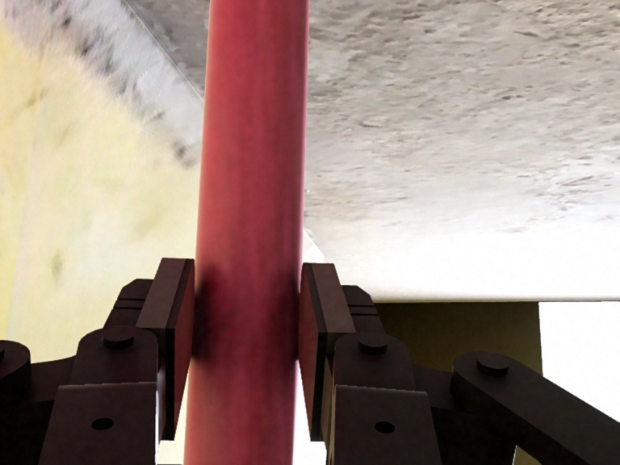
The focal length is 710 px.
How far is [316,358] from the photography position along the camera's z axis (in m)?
0.12

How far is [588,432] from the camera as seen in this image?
9.6cm

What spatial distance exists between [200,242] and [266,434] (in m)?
0.04

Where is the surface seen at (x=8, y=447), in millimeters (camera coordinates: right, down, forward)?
(-44, 31, 103)

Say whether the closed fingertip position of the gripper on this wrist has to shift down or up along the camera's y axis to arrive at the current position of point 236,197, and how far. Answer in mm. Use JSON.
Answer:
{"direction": "up", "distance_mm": 25}

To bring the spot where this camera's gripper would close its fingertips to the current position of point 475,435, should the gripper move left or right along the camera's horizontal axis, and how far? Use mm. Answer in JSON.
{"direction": "right", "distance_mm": 39}

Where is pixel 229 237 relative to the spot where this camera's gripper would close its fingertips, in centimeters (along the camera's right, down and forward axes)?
(-0.4, -1.6, 0.1)

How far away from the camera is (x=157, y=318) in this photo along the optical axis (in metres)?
0.12

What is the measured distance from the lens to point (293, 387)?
0.15m

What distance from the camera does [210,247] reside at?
6.10 inches

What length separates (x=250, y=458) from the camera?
0.14 meters

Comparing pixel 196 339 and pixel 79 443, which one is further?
pixel 196 339

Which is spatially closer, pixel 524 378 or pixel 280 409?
pixel 524 378

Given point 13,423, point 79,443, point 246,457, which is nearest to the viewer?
point 79,443

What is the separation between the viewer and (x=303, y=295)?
15.1cm

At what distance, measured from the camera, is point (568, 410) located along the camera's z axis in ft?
0.33

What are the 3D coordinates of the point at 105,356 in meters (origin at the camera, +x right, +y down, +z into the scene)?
(-0.031, 0.019, 0.107)

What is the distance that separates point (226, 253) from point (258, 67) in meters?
0.04

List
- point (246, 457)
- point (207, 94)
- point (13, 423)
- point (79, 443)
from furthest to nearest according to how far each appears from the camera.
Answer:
point (207, 94) > point (246, 457) > point (13, 423) > point (79, 443)

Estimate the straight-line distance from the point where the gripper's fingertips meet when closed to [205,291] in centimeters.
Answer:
1.1

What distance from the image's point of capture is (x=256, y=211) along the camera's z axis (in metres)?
0.15

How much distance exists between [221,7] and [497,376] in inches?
4.22

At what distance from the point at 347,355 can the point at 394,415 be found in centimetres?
2.5

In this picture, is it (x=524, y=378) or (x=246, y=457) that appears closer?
(x=524, y=378)

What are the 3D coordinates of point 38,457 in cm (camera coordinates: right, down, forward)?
(-4.0, 3.3, 10.5)

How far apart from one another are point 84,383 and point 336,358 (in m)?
0.04
